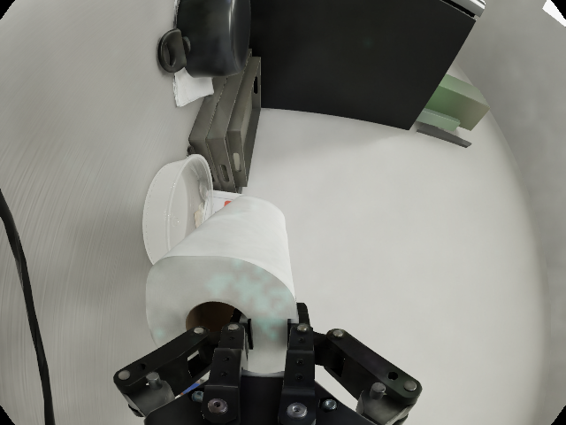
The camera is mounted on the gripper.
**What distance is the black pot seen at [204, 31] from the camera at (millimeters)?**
Somewhere near 314 mm.

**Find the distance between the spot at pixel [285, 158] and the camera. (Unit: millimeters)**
Somewhere near 882 mm.

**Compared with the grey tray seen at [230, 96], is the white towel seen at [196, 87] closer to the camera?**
yes

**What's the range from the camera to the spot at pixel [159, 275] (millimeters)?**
That's 122 mm.

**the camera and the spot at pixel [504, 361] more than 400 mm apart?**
yes

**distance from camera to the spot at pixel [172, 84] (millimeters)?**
Looks like 368 mm.

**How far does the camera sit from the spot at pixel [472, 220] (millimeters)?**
The spot at pixel [472, 220] sits about 834 mm away.

